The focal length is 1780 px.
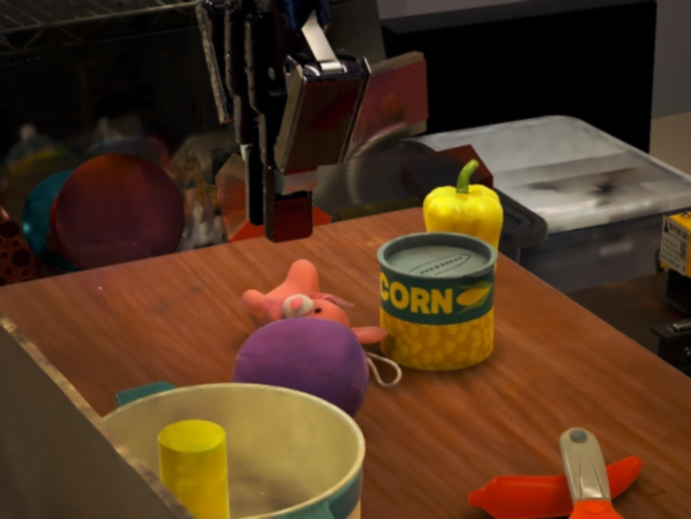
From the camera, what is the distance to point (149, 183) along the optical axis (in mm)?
2279

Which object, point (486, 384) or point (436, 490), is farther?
point (486, 384)

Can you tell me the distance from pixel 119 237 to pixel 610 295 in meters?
1.16

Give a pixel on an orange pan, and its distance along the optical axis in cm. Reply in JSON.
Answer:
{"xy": [591, 462], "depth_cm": 81.1}

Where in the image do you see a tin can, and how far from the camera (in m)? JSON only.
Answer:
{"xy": [459, 311], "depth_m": 0.956}

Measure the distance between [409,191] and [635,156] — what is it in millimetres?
407

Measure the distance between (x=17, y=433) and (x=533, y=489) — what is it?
0.25m

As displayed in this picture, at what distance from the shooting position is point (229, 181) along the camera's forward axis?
2501 mm

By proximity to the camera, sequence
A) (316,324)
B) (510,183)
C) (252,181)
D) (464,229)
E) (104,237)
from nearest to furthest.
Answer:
(252,181), (316,324), (464,229), (104,237), (510,183)

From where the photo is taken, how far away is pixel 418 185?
2.44 metres

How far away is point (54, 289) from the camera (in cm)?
108.2

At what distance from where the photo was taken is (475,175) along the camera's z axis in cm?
246.6

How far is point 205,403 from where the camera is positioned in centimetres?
82.4

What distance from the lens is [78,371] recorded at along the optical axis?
3.204ft

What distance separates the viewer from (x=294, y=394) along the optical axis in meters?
0.81

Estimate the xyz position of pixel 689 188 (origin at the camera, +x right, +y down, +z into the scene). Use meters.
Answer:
(0.495, -0.102, 2.562)

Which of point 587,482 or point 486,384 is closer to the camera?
point 587,482

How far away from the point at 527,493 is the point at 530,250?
5.366 ft

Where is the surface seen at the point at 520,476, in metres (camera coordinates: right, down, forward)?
(0.081, 0.100, 0.822)
